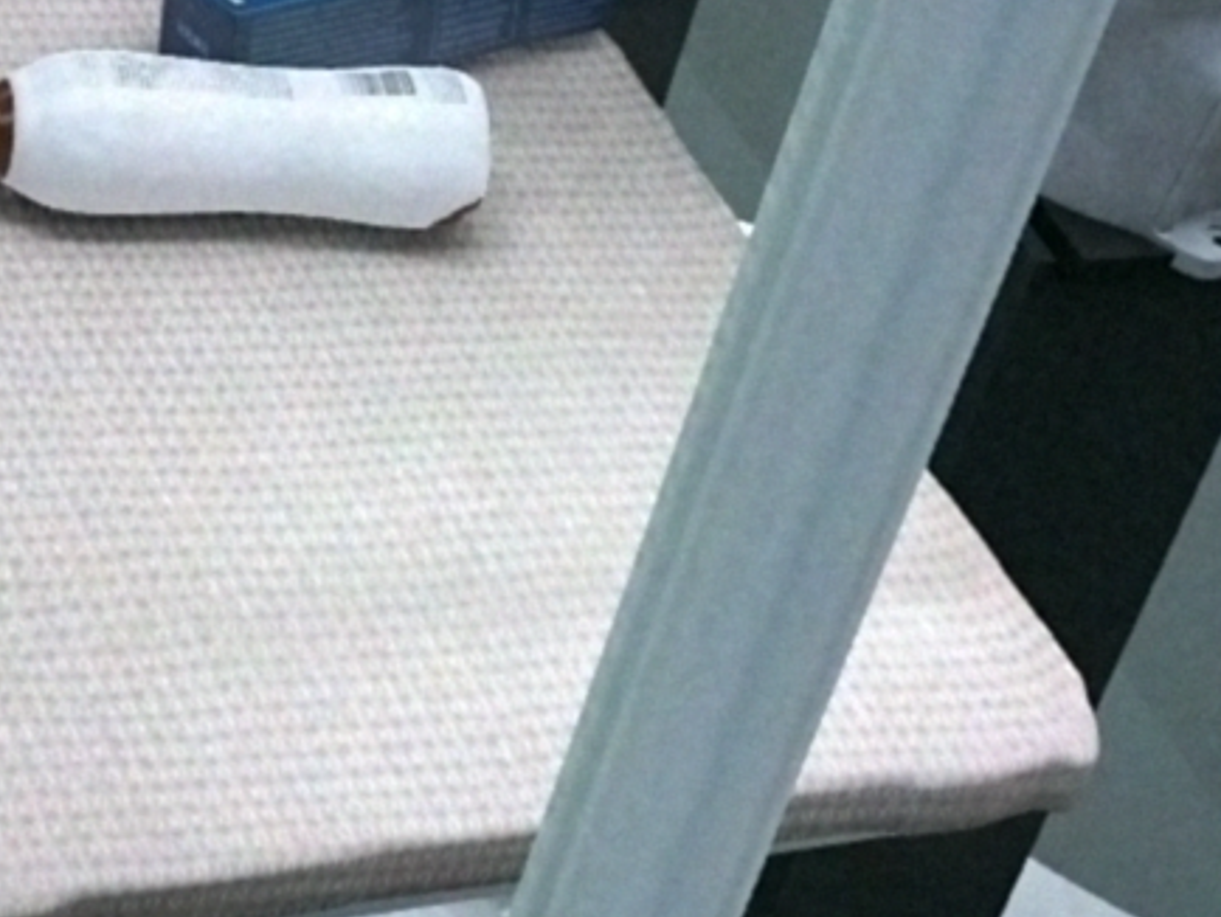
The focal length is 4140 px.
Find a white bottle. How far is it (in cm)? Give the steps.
Location: (57, 147)
Edge pixels: (230, 210), (237, 65)
Span in pixels = sqrt((237 - 230)**2 + (210 - 65)**2) = 145 px
Physical span ~ 5.6 cm
Depth = focal length * physical span / span in pixels = 4140 * 5.6 / 145 = 159.9 cm
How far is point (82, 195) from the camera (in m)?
1.566
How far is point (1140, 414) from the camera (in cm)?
182.5
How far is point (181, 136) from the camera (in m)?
1.566
